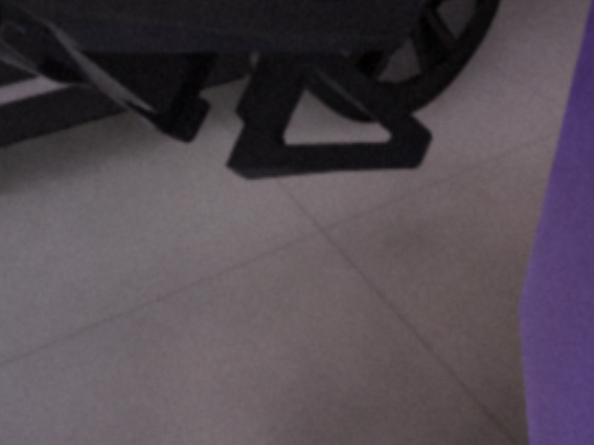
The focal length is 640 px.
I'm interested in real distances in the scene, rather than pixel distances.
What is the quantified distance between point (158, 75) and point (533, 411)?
0.743ft

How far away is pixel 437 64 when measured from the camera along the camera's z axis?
159.5cm

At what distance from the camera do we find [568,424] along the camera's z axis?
231mm

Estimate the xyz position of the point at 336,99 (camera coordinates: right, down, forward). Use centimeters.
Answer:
(9.5, -29.4, 150.3)

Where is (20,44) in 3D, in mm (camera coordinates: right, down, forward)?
(-90, -58, 212)

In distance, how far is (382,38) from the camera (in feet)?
0.45

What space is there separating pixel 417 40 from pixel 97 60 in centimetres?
145.1

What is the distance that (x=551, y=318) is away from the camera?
274mm

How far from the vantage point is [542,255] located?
0.999 ft

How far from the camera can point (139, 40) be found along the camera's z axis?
145mm

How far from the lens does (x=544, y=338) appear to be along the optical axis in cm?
28.4

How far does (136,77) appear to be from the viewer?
184 millimetres

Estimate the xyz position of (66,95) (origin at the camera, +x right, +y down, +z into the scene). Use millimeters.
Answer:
(-427, -240, 1212)

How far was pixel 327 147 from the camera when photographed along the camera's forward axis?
0.25 m
